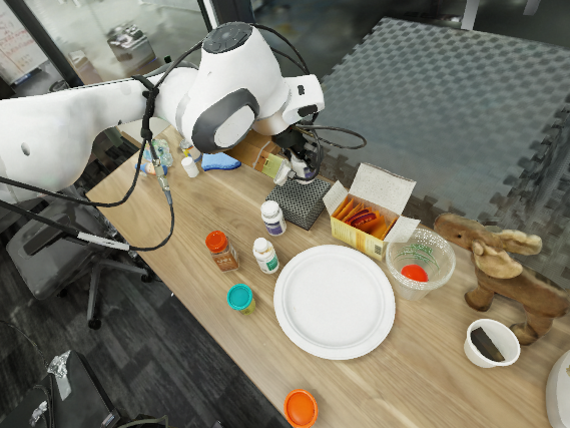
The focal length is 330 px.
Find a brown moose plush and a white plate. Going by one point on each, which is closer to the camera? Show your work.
Brown moose plush: at (491, 269), depth: about 46.3 cm
White plate: at (339, 312), depth: about 61.7 cm
Compare the depths: 46.3 < 61.7
Answer: brown moose plush
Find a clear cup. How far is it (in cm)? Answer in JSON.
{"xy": [413, 243], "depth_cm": 56.3}
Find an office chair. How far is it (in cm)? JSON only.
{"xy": [37, 264], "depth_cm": 166.5}
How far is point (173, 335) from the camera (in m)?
1.785
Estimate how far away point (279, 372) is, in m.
0.583
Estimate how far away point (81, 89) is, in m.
0.430
